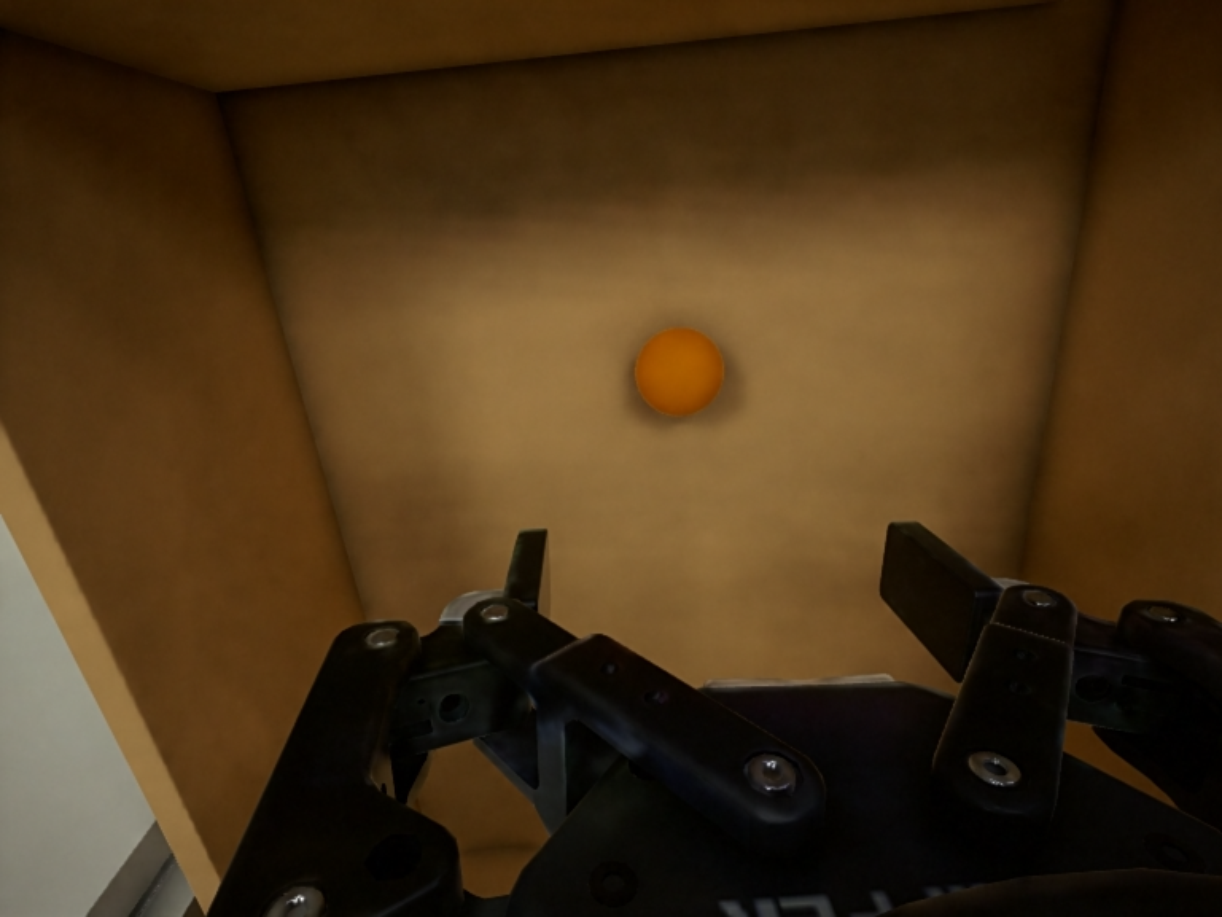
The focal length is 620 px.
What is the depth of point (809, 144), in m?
0.27
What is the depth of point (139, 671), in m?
0.19
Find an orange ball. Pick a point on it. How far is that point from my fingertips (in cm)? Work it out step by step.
Where the fingertips would meet: at (708, 538), depth ≈ 17.2 cm
Orange ball: at (697, 365), depth ≈ 26.4 cm
Forward = object depth - fingertip depth = 26.4 - 17.2 = 9.2 cm
Right of the fingertips ≈ 1.0 cm
Down from the fingertips ≈ -6.2 cm
Total distance = √(forward² + right² + down²) = √(9.2² + 1.0² + (-6.2)²) = 11.1 cm
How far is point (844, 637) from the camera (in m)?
0.36
